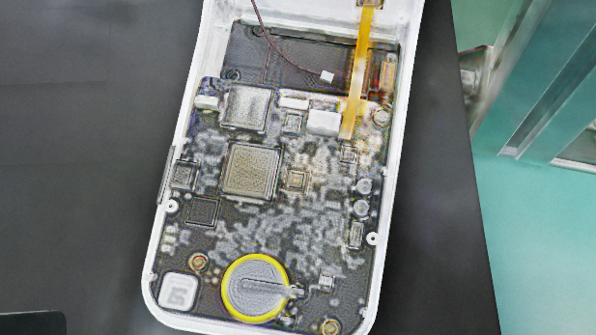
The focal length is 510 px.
- What's the depth to the spot at (341, 97)?
Options: 6.8 inches | 3.3 inches
- 6.8 inches
- Taking 4.1 inches as the threshold, is the spot at (13, 216) beyond it from the camera?
Options: Yes | No
- Yes
- I'd like the distance from the camera to the spot at (131, 236).
Options: 6.9 inches | 3.3 inches | 1.6 inches
- 6.9 inches
- Tell me: the spot at (137, 122) or the spot at (593, 143), which is nearer the camera?
Options: the spot at (593, 143) | the spot at (137, 122)
- the spot at (137, 122)
- From where this photo was taken, how far away is the spot at (114, 160)?
Options: 3.6 inches | 7.2 inches
- 7.2 inches
